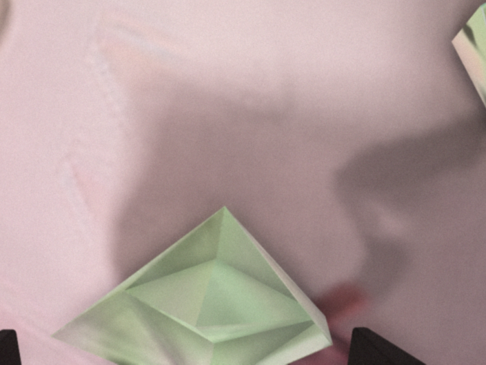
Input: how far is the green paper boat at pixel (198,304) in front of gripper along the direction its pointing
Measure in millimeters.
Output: 11 mm
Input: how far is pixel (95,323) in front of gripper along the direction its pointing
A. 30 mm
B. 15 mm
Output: B
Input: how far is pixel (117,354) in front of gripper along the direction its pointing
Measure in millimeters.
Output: 11 mm
